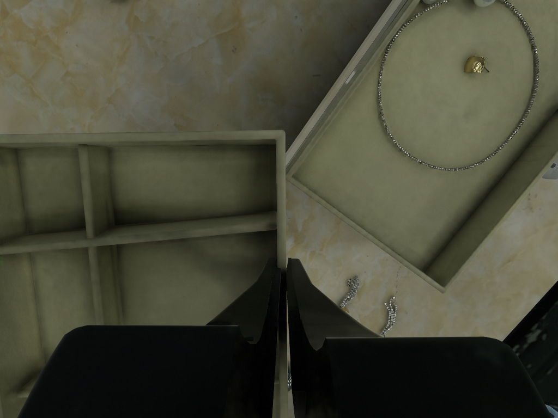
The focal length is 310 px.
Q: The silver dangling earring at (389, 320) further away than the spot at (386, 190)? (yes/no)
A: Yes
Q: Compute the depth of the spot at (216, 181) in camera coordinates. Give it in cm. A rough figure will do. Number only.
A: 15
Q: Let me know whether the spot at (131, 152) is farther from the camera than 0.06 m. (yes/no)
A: Yes
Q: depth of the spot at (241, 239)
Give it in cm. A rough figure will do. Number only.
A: 15
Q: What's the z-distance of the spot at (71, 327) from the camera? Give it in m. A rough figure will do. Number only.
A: 0.16
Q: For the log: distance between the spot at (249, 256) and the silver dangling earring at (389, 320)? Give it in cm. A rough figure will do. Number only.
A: 26
